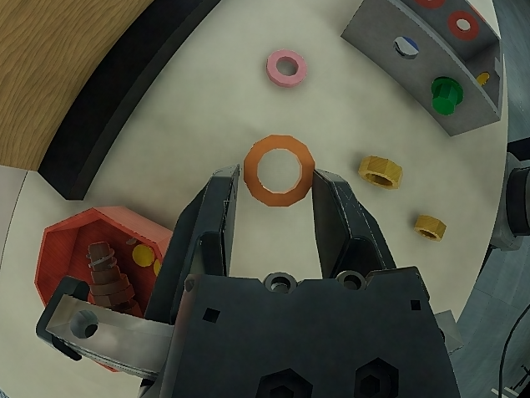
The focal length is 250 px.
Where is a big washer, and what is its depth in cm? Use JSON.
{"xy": [279, 142], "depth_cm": 10.4}
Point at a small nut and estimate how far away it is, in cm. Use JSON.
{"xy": [425, 227], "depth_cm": 13.1}
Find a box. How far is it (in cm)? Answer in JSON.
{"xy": [389, 38], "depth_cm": 13.2}
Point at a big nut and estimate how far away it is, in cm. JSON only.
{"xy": [375, 171], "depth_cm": 12.8}
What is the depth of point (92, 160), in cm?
13.1
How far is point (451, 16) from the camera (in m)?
0.143
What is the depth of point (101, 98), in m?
0.129
